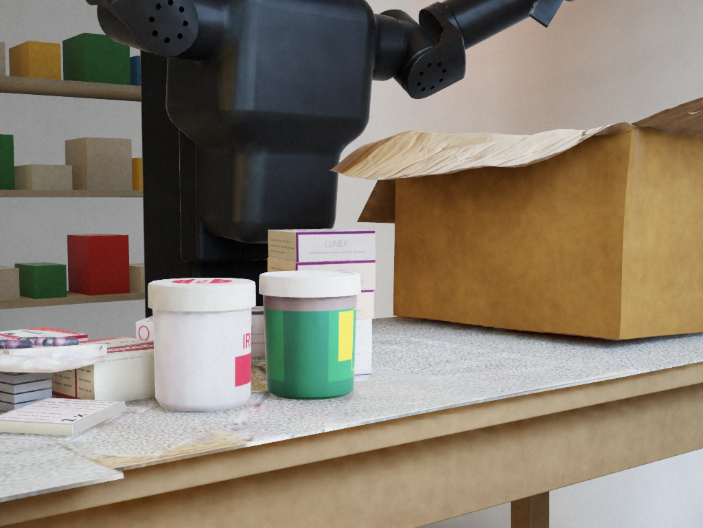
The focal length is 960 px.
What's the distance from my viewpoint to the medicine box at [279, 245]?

about 88.6 centimeters

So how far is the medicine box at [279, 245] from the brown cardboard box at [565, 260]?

about 33.9 centimeters

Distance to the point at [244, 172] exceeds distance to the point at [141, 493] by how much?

about 74.5 centimeters

